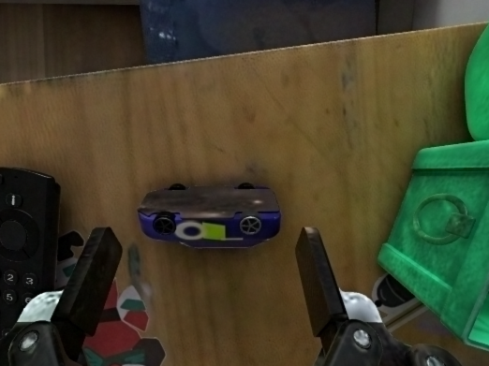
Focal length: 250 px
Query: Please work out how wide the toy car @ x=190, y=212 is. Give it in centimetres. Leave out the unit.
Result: 3.3
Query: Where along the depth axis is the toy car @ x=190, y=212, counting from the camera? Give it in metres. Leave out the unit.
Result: 0.113
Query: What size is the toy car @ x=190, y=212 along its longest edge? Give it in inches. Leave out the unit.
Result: 2.6
